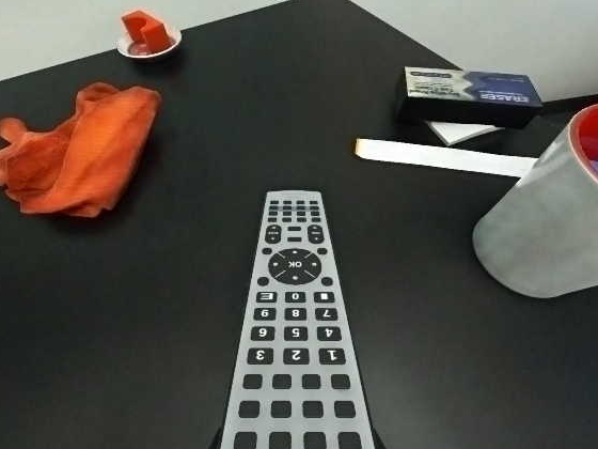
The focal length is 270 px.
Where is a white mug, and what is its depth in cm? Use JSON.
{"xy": [589, 233], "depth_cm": 13.8}
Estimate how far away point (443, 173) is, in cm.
26.7
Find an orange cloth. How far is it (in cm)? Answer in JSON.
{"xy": [105, 139], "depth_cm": 25.4}
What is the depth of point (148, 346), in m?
0.190
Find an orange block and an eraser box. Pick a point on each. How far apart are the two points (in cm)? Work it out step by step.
Orange block: at (143, 31), depth ≈ 34.5 cm
Eraser box: at (446, 94), depth ≈ 27.1 cm
Gap across the image ≈ 35.9 cm
Depth gap = 34.5 - 27.1 = 7.4 cm
Total distance = √(gap across the image² + depth gap²) = √(35.9² + 7.4²) = 36.7 cm
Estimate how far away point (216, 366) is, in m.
0.183
